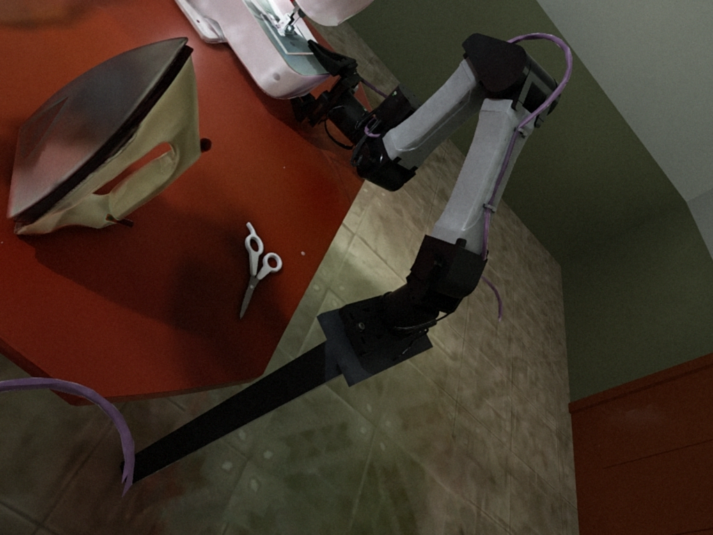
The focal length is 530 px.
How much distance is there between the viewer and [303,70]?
81.7 centimetres

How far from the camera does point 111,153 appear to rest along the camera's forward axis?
1.395 ft

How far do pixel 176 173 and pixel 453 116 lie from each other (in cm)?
42.9

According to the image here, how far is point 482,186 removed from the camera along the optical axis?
2.222 feet

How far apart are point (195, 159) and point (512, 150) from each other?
403 millimetres

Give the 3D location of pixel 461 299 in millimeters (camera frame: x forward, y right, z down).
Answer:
(735, 145, 44)

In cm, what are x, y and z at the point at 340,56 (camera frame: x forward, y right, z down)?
(87.4, -2.6, -34.7)

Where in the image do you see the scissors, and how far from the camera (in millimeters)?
(247, 295), 641 millimeters

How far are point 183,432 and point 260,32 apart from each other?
0.77 meters

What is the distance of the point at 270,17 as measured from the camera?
81.5cm

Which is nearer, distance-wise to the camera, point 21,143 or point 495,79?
point 21,143

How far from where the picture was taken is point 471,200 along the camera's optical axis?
26.86 inches

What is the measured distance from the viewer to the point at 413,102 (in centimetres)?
84.6

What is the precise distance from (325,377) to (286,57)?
0.49 m

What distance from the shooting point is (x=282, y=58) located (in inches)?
31.19

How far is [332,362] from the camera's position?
810mm

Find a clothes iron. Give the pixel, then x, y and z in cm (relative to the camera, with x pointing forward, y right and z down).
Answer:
(92, 136), at (42.1, -20.9, -10.3)

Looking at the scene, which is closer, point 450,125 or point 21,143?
point 21,143
